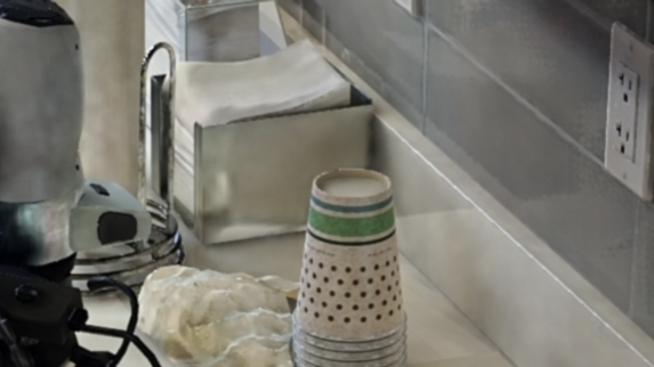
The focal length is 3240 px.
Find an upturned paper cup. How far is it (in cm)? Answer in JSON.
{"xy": [346, 258], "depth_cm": 246.4}
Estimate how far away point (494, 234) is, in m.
2.55
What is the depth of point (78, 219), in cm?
223.4
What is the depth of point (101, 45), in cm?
263.9
